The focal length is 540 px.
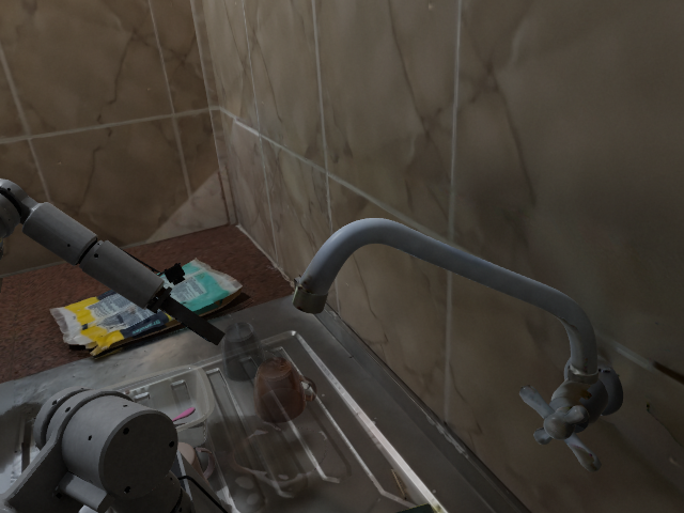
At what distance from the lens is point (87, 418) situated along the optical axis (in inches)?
14.79

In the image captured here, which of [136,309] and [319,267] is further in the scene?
[136,309]

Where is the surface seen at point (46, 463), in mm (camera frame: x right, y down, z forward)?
(-202, 142, 371)

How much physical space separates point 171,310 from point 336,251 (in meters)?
0.39

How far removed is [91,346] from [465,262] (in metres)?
0.91

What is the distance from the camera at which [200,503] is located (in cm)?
51.8

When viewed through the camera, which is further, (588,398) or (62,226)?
(62,226)

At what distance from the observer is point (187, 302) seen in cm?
114.8

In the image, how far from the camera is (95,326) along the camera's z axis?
3.690 ft

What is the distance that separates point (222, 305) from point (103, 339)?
24.7cm

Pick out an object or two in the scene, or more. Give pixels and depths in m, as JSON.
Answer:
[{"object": "tap cross handle", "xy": [589, 463], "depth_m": 0.420}, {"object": "white tap spout", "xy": [517, 284], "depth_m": 0.421}, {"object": "amber glass cup", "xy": [284, 405], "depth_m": 0.869}]

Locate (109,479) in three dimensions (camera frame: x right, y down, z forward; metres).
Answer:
(-0.151, 0.145, 0.351)

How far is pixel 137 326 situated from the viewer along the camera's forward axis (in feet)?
3.61

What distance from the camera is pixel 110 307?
1.20m

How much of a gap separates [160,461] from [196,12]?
1261mm

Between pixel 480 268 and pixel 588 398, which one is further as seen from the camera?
pixel 588 398

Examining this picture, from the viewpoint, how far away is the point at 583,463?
423 millimetres

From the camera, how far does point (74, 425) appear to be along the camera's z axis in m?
0.38
